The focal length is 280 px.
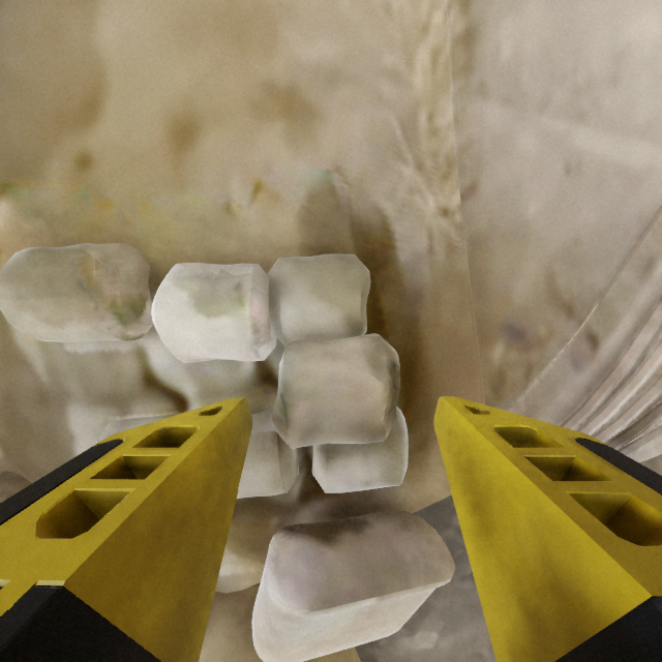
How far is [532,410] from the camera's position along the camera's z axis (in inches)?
6.52

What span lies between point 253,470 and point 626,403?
0.209 m

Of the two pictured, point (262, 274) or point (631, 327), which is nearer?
point (262, 274)

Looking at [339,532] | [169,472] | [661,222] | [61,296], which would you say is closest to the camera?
[169,472]

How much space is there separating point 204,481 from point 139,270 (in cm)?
9.9

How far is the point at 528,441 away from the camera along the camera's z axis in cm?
7.2

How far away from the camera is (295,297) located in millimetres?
111

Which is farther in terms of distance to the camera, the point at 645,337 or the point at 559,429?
the point at 645,337

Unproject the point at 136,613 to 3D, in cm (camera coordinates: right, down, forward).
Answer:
(-3.3, 4.8, 4.7)

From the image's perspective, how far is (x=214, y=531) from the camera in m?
0.073

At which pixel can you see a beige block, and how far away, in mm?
(326, 584), 111 mm

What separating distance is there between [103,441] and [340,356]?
0.225 feet

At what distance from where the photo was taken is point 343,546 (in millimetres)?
125

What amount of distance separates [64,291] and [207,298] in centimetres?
5.2

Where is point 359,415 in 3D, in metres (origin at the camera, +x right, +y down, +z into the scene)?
(0.009, 0.028, 0.092)

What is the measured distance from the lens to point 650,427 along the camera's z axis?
0.523ft

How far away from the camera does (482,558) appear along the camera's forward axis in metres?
0.069

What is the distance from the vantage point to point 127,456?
62 mm
